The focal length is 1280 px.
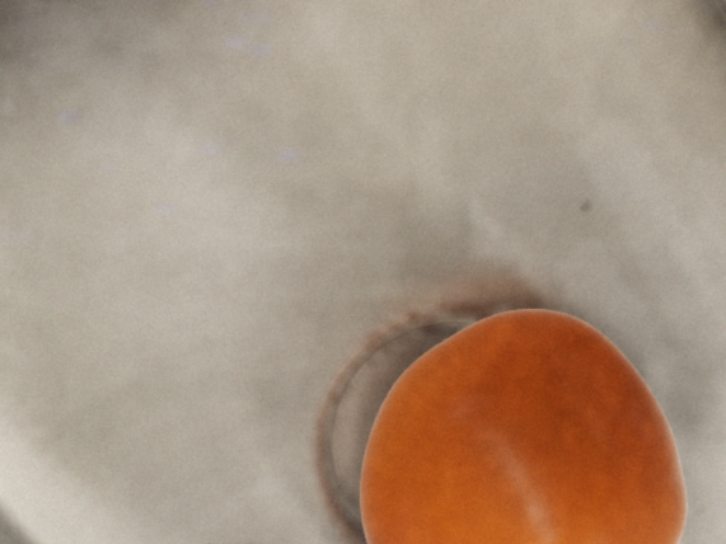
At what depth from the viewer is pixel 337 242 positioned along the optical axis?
187mm

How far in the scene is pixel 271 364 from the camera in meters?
0.19

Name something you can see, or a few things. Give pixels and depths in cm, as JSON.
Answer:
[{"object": "orange toy", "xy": [463, 511], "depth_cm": 17.4}]

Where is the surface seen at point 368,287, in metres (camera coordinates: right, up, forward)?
(0.001, -0.002, 0.189)

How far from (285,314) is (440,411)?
0.092 feet

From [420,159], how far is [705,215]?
0.05 m

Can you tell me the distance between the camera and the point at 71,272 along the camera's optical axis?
7.03 inches

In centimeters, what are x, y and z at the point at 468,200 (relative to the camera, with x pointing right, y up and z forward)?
(1.5, 1.1, 19.0)

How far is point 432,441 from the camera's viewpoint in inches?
6.90

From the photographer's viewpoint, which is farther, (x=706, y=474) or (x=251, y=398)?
(x=706, y=474)

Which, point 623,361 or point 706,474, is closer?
point 623,361

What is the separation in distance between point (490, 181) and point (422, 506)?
0.160 feet

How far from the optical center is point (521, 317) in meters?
0.18

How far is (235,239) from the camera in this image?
0.600ft

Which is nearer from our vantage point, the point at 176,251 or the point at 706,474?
the point at 176,251

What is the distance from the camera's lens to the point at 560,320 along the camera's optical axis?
18.0 centimetres

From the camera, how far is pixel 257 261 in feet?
0.60

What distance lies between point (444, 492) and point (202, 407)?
0.126ft
